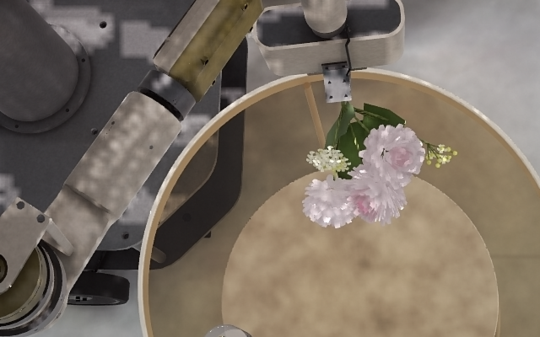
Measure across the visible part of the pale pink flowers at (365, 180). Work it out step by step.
True span ≈ 14.2 cm
Endpoints: (336, 228), (404, 119)
Span in the image = √((404 - 336)² + (228 - 119)²) = 128 px
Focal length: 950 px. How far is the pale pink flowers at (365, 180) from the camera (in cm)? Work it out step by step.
Depth = focal length · true span / span in the image = 950 · 14.2 / 128 = 105.4 cm
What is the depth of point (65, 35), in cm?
159.2
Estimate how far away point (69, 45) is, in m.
1.586
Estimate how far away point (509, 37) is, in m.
1.869
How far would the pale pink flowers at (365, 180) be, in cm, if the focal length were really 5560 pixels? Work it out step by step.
Depth = focal length · true span / span in the image = 5560 · 14.2 / 128 = 616.8 cm
